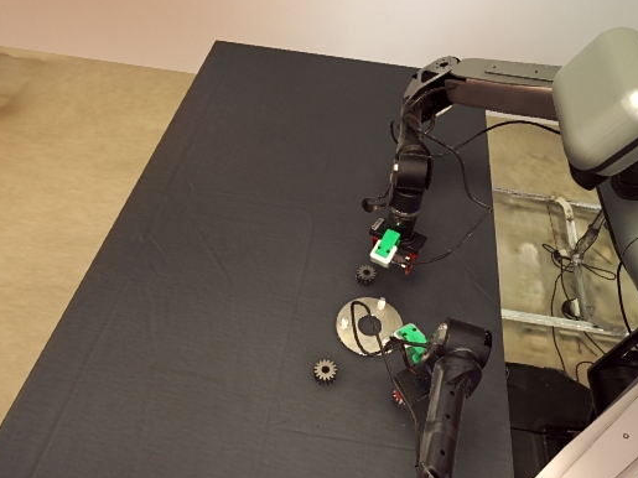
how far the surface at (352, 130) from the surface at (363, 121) ~5 cm
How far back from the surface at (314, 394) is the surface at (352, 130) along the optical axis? ~51 cm
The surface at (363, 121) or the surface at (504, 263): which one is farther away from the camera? the surface at (504, 263)
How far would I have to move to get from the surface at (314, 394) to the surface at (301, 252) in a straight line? ~34 cm
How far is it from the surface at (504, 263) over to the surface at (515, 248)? ~12 cm
